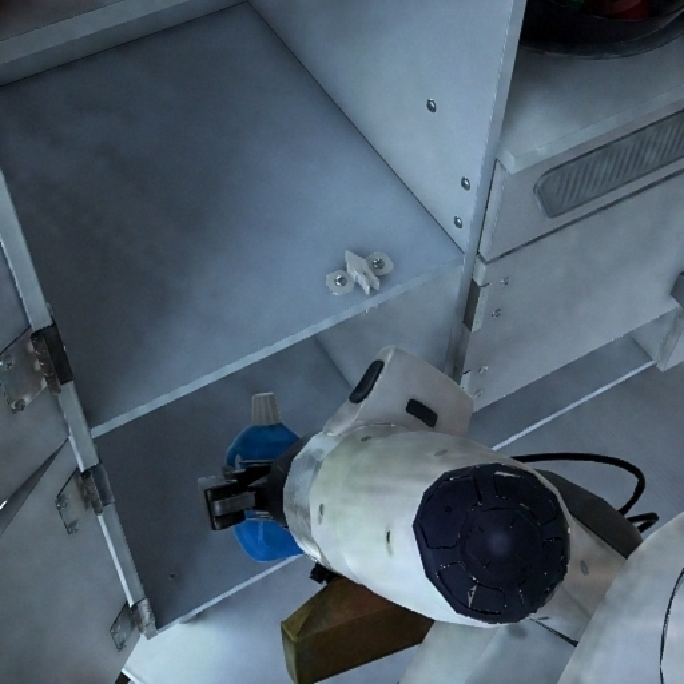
Question: For my depth test, please say which of the surface at (500, 469) and the surface at (388, 86) is the farther object.
Answer: surface at (388, 86)

Question: the surface at (672, 601) further than 0.65 meters from cam
(Y/N)
Answer: N.

Question: Please report the distance between the lens and the surface at (532, 527). Give it in metres. Leave out the unit.
Answer: 0.456

Question: the depth at the surface at (207, 544)? Give it in metres. Leave out the unit.
Answer: 0.820

Question: Now determine: the surface at (519, 413) or the surface at (95, 629), which is farther from the camera?
Answer: surface at (519, 413)

Question: Estimate how far the surface at (207, 544) lies from the surface at (532, 527) in the physical scene. Give it in metres. Leave out the unit.
Answer: 0.417

